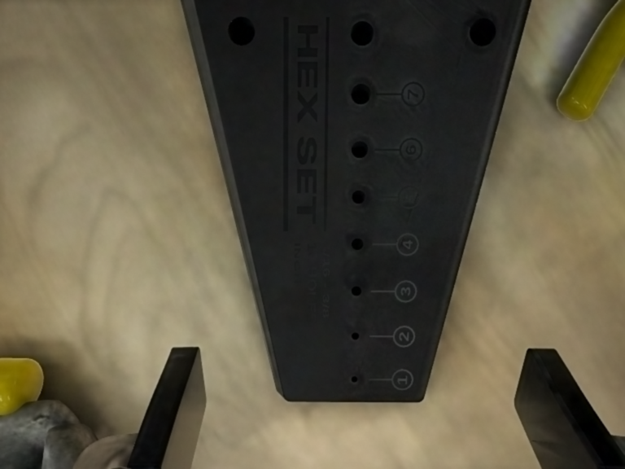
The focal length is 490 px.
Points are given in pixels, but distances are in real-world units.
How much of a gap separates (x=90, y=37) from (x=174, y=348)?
13.8 centimetres

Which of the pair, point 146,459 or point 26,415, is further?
point 26,415

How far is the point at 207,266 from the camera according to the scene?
19.2 centimetres

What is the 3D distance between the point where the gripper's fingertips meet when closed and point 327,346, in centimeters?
3.0

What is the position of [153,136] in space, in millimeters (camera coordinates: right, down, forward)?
(-63, -39, 194)

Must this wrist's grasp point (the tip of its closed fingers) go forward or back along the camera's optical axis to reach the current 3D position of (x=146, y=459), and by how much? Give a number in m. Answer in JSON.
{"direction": "back", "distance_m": 0.048}

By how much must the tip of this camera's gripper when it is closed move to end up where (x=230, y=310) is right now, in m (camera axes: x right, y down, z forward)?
(-0.045, -0.002, 0.047)

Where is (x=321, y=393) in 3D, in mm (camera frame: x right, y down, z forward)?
(3, 57, 175)

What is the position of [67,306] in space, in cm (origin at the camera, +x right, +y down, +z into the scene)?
(-9.5, 2.8, 19.2)

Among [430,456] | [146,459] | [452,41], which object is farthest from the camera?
[430,456]

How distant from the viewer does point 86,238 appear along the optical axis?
19.2cm

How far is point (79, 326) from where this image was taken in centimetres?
19.1

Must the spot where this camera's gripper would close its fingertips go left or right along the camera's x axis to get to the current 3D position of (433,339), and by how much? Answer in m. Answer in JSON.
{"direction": "right", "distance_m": 0.029}

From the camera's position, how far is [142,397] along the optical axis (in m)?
0.190

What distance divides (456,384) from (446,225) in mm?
66

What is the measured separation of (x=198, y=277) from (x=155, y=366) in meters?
0.038

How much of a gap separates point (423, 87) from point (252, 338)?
111 mm

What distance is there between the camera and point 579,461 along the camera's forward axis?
10.2 cm

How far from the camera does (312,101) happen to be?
161 millimetres

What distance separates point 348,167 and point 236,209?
0.147 ft

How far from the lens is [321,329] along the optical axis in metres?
0.172

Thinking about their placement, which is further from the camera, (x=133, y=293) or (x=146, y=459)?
(x=133, y=293)

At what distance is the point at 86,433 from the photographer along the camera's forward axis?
6.90 inches

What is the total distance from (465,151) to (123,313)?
0.140 meters

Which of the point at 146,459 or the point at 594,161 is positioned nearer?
the point at 146,459

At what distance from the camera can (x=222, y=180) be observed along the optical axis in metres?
0.193

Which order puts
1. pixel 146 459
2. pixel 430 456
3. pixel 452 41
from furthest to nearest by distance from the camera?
pixel 430 456, pixel 452 41, pixel 146 459
